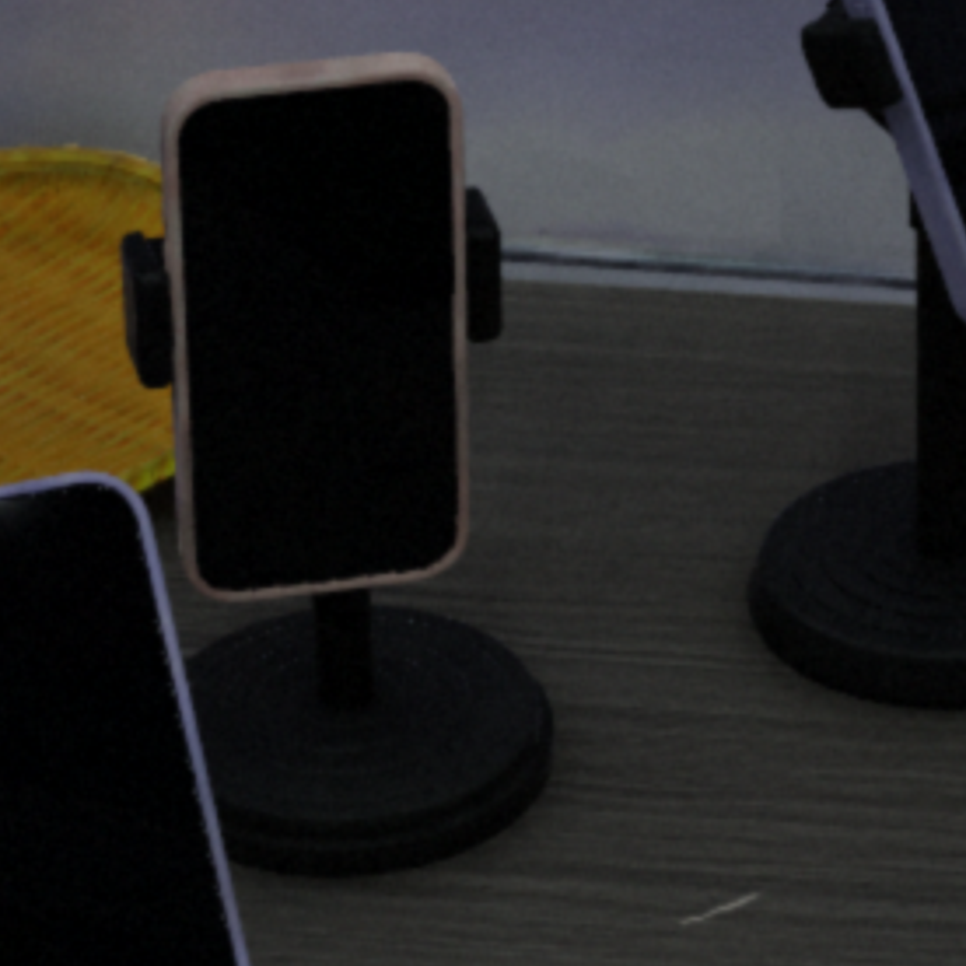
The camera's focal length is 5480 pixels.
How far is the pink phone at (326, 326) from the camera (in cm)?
139.8
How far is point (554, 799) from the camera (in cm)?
149.7
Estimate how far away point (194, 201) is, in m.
1.366
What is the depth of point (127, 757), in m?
1.298
